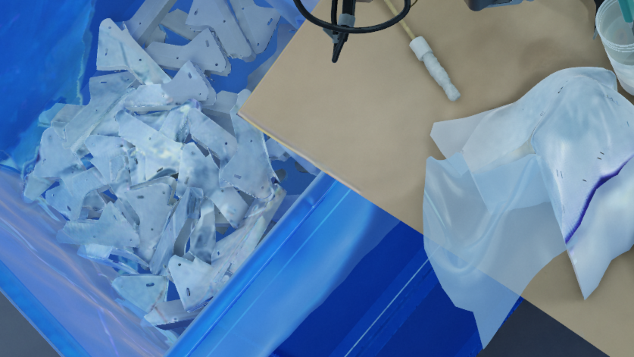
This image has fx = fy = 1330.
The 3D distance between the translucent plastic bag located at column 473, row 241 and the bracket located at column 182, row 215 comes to 2.0 feet.
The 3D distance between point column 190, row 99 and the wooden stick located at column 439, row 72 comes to 1.8 feet.
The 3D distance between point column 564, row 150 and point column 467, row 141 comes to 0.5 feet.
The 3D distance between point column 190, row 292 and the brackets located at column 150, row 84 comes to 1.2 feet.
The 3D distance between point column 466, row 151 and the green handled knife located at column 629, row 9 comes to 0.8 feet.
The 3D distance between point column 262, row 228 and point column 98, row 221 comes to 0.9 feet.
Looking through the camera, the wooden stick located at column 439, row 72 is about 4.5 feet away.
